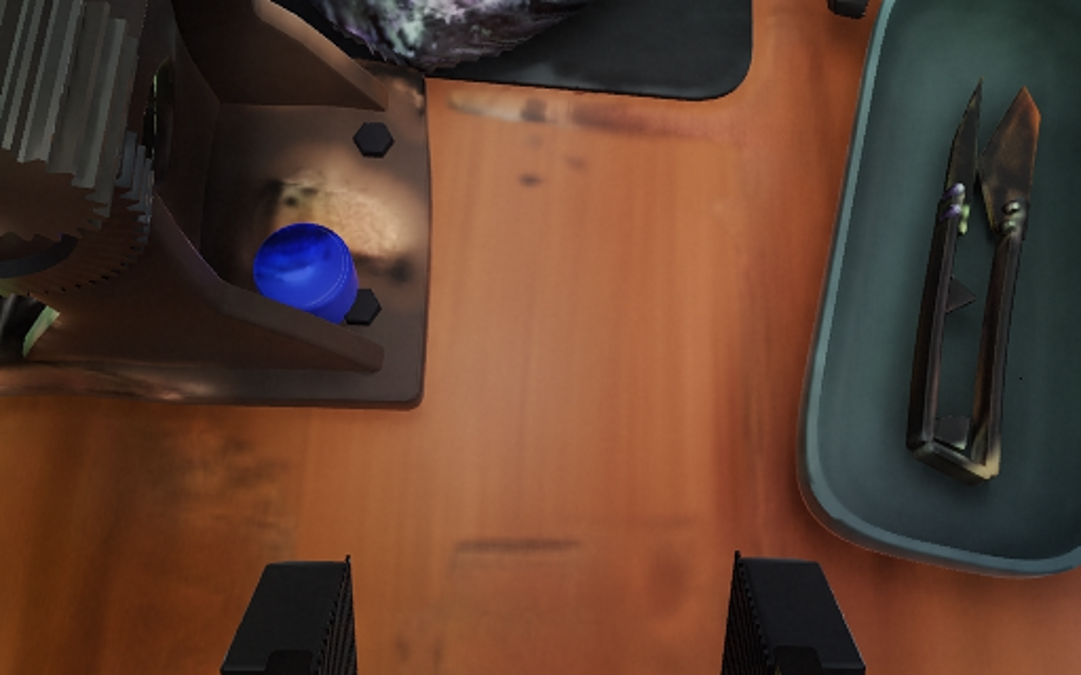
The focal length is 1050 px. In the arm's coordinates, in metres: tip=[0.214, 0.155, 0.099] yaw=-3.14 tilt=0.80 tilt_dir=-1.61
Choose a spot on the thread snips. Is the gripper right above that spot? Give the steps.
Thread snips: at (1018, 129)
Where the gripper would land: below the picture
Offset right in the picture ≈ 0.126 m
Offset up in the picture ≈ 0.134 m
Picture right, in the arm's axes = (cos(yaw), sin(yaw)) = (cos(-3.14), sin(-3.14)) = (-1.000, -0.002)
Picture up, in the arm's axes = (-sin(yaw), cos(yaw)) = (0.002, -1.000)
Move = offset right * picture right + offset up * picture up = 0.126 * (-1.000, -0.002) + 0.134 * (0.002, -1.000) = (-0.126, -0.134) m
New position = tip + move = (0.214, 0.155) + (-0.126, -0.134) = (0.088, 0.021) m
Length of the move = sqrt((-0.126)^2 + (-0.134)^2) = 0.184 m
Lined up (within 0.02 m)? 0.184 >= 0.02, so no
